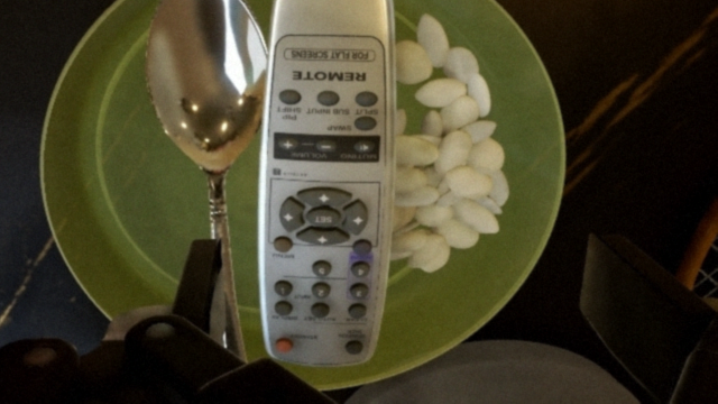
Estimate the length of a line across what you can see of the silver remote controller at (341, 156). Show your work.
Actual span ~ 4.5 cm
Opposite edges: (259, 153), (395, 159)
Span in the image = sqrt((395 - 259)**2 + (159 - 153)**2) = 136 px
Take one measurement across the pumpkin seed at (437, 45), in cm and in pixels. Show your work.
Actual span ~ 1.8 cm
Opposite edges: (420, 19), (447, 61)
Span in the image = sqrt((447 - 420)**2 + (61 - 19)**2) = 50 px
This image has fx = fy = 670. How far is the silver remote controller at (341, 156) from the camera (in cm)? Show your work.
Depth = focal length * actual span / span in the image = 670 * 4.5 / 136 = 22.2 cm
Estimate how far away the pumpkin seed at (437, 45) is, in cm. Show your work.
Depth = focal length * actual span / span in the image = 670 * 1.8 / 50 = 24.1 cm
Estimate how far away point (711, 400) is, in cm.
8.7
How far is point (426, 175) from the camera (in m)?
0.254
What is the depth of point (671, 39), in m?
0.237
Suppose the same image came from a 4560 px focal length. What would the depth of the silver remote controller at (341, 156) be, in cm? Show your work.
Depth = focal length * actual span / span in the image = 4560 * 4.5 / 136 = 150.9 cm
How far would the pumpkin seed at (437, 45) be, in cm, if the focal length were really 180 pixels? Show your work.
Depth = focal length * actual span / span in the image = 180 * 1.8 / 50 = 6.5 cm
